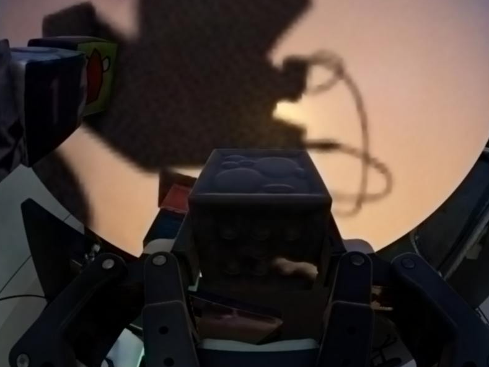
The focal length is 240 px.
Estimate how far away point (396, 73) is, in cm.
23.4
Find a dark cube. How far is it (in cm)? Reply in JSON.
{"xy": [50, 114], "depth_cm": 12.3}
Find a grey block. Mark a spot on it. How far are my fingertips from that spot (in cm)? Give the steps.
Where the fingertips would meet: pixel (258, 215), depth: about 11.9 cm
Grey block: pixel (263, 219), depth: about 8.8 cm
Forward = object depth - fingertip depth = 8.8 - 11.9 = -3.1 cm
Right of the fingertips: about 0.2 cm
Down from the fingertips: about -0.6 cm
Straight-line distance = sqrt(forward^2 + right^2 + down^2) = sqrt((-3.1)^2 + 0.2^2 + (-0.6)^2) = 3.2 cm
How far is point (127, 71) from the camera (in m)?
0.228
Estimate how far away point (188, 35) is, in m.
0.218
